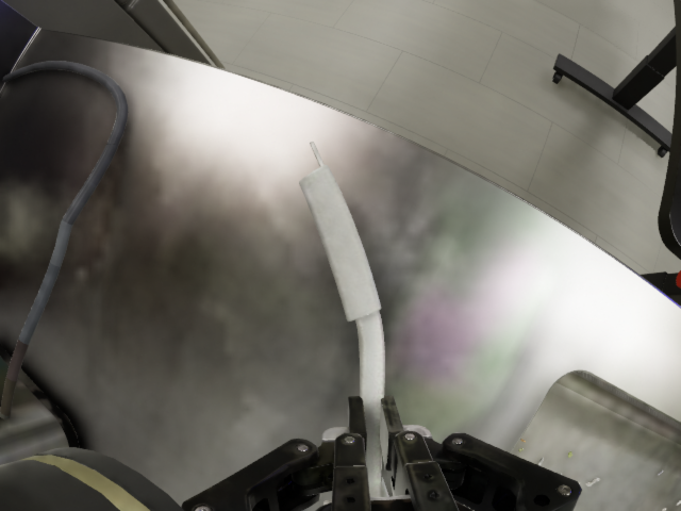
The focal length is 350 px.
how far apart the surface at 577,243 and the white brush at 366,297 Roughly 15 centimeters.
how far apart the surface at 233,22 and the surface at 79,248 Roughly 146 centimeters.
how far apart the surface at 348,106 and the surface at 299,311 Roughly 109 centimeters.
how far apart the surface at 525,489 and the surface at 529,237 Roughly 16 centimeters.
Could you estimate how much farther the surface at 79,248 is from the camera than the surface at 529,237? Roughly 5 centimeters.
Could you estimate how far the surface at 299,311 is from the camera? Roughly 22 centimeters.
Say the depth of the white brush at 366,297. Roughly 17 centimeters.
